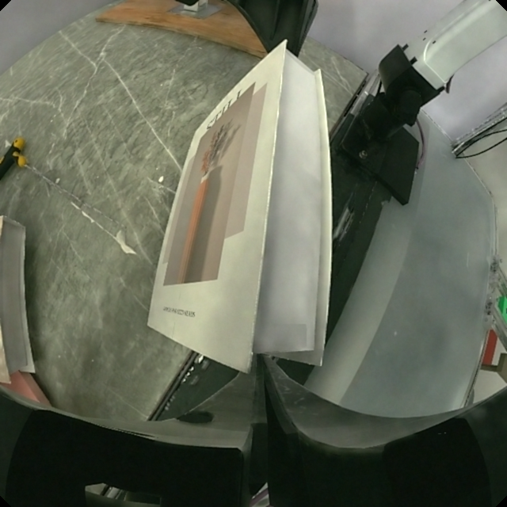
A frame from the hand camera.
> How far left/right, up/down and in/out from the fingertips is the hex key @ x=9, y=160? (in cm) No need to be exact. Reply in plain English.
That's 34 centimeters left, 11 centimeters up and 16 centimeters forward.
